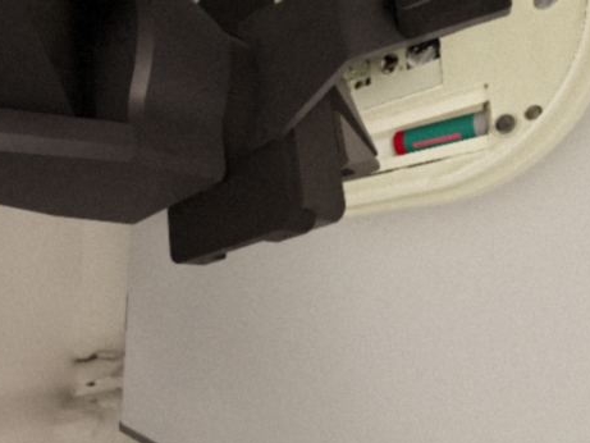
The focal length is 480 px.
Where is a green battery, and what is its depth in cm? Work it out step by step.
Location: (439, 131)
Endpoints: (392, 145), (487, 121)
Size in pixels = sqrt((487 - 392)^2 + (145 - 121)^2) = 98 px
Real size ≈ 4.7 cm
Distance from the camera = focal length * real size / size in pixels = 480 * 4.7 / 98 = 23.0 cm
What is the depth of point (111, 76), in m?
0.13
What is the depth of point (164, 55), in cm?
12.6
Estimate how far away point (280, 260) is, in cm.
35.6
